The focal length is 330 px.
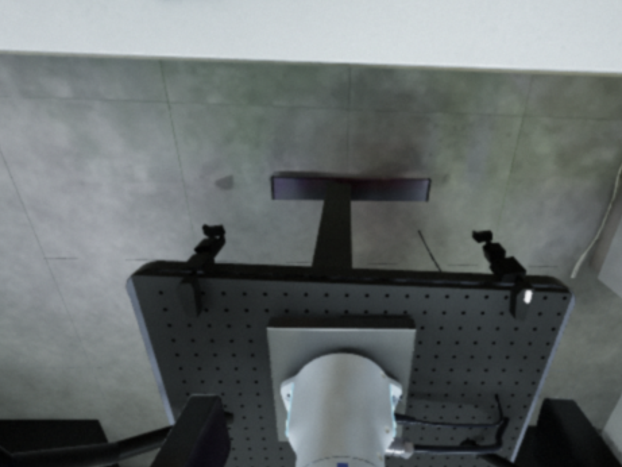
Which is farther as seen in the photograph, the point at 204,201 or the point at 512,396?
the point at 204,201

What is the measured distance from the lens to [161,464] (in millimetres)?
73

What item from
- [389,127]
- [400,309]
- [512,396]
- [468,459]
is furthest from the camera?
[389,127]

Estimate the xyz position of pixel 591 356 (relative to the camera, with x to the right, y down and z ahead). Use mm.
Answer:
(1361, 600, 1437)

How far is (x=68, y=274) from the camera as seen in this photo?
1.51 meters

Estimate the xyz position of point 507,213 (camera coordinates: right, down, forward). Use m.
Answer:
(0.762, -0.075, 1.189)

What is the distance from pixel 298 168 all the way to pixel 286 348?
0.81m

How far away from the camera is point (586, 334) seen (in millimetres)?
1385

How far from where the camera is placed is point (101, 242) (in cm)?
142.4

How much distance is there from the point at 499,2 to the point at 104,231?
4.878 feet

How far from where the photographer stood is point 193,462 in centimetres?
7.7

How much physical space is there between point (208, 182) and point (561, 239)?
1.38m

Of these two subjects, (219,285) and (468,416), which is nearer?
(219,285)

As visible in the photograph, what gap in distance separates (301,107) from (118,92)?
58.7cm

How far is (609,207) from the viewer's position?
1.12 meters

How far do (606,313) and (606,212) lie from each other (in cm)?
52.2

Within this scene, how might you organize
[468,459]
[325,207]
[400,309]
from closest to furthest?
1. [400,309]
2. [468,459]
3. [325,207]

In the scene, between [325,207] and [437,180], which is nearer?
[325,207]

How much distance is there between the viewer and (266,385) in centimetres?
58.3

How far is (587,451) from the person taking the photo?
6.4 centimetres

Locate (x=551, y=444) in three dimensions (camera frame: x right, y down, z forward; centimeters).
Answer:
(6.1, 5.3, 7.6)

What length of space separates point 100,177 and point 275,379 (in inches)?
43.83

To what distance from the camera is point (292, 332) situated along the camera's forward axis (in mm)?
495
